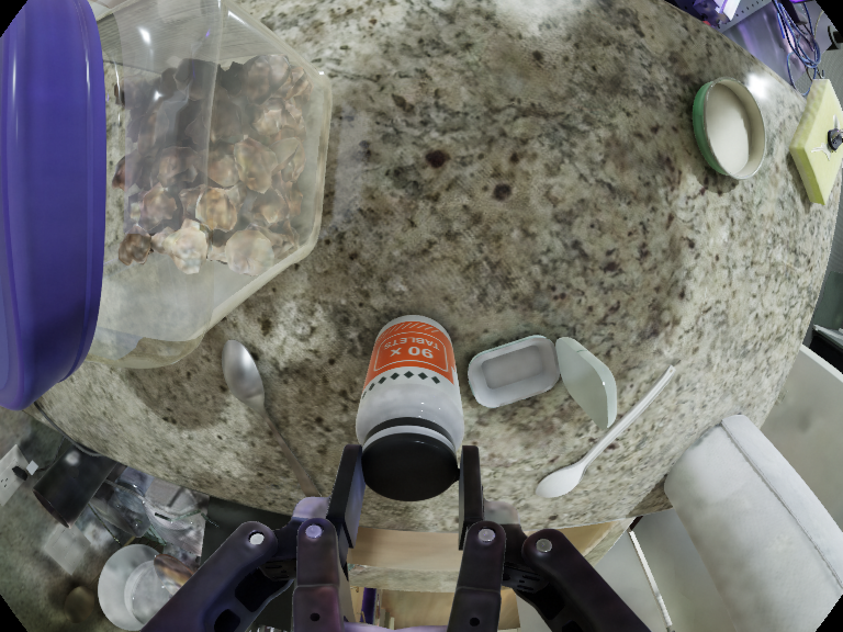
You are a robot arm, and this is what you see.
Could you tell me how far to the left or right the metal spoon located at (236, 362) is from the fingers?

left 5.0 in

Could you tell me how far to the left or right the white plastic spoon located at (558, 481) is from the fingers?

right 4.9 in

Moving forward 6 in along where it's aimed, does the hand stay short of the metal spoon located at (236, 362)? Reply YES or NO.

NO

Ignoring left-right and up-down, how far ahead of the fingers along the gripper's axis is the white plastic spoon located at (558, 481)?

3.5 in

